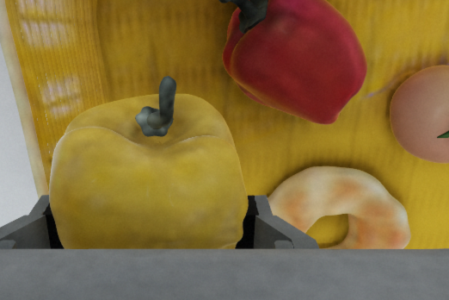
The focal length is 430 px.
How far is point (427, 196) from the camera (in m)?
0.310
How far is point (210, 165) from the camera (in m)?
0.131
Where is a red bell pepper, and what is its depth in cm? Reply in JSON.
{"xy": [317, 45], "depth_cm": 20.7}
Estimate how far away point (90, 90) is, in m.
0.269
